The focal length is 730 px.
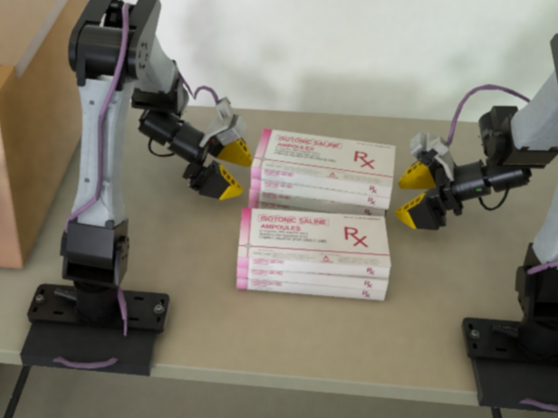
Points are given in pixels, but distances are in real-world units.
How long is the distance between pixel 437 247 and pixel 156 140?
496 mm

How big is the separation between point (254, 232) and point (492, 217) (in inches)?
17.17

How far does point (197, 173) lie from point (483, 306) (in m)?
0.493

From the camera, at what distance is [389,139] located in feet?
4.806

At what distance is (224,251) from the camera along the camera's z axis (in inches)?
46.95

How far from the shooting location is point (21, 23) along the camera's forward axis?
110.3cm

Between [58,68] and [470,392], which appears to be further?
[58,68]

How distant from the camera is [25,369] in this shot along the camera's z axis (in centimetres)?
163.5

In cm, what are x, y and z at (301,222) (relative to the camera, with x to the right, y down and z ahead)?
(3.4, 2.0, 115.2)

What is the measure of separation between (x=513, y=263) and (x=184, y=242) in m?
0.528

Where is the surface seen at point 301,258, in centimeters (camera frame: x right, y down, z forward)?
(3.2, 7.2, 108.9)

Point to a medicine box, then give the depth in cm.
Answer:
(322, 254), 109.8 cm

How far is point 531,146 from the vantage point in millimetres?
1061

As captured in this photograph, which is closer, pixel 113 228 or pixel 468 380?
pixel 113 228

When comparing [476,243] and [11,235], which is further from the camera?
[476,243]

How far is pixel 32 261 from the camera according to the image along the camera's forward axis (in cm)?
114.6

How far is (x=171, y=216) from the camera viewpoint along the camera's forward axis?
4.099 feet

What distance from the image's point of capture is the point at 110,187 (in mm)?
957
